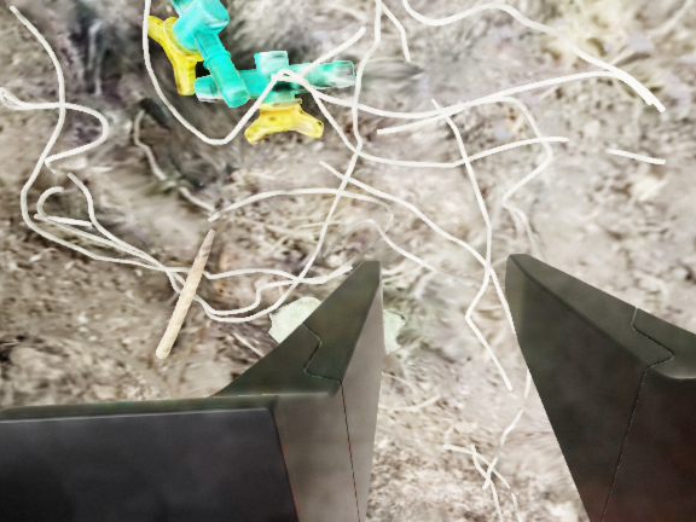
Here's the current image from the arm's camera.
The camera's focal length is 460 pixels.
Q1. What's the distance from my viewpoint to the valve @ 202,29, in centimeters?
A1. 27.6 centimeters.

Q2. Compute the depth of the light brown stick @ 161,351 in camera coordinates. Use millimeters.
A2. 365 millimeters.

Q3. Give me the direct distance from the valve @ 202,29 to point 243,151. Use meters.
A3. 0.078 meters.

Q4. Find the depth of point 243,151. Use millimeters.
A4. 326 millimeters.

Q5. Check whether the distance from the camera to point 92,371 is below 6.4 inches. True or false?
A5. False.

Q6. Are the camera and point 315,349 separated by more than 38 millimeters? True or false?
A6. True.

